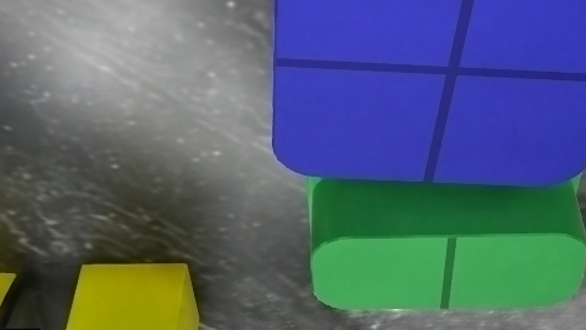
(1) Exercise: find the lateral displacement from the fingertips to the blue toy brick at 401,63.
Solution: 0.006 metres to the right
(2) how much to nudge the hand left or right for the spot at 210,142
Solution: 0.037 metres to the left
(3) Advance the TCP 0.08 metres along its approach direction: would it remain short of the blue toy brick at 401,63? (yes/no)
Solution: no
